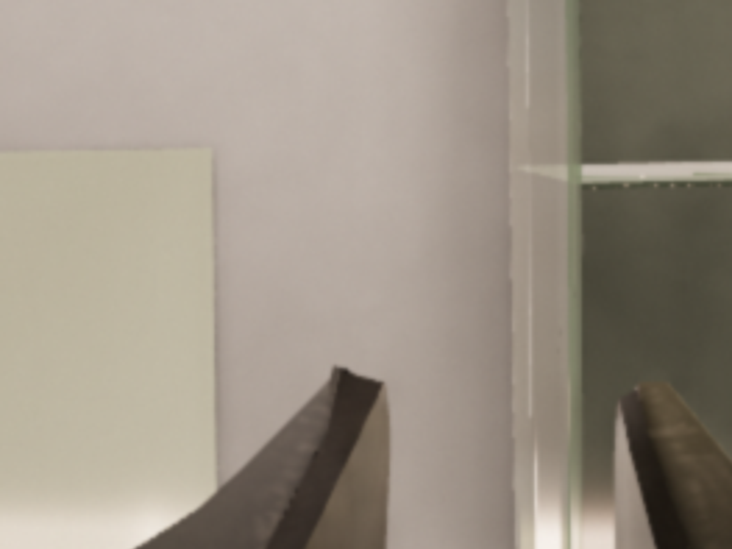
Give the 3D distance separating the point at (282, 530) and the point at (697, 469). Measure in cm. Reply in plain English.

The 3D distance between the point at (282, 530) and the point at (697, 469) comes to 3.2 centimetres.

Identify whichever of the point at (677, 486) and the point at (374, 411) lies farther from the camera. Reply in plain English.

Of the two, the point at (677, 486) and the point at (374, 411), the farther is the point at (374, 411).

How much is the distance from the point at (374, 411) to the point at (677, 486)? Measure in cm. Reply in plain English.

The real-world distance between the point at (374, 411) and the point at (677, 486) is approximately 3.2 centimetres.

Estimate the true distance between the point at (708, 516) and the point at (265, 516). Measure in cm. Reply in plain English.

Measured in 3D, the distance from the point at (708, 516) to the point at (265, 516) is 3.0 centimetres.

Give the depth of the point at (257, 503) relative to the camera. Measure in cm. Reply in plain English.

The picture puts the point at (257, 503) at a depth of 11.2 centimetres.

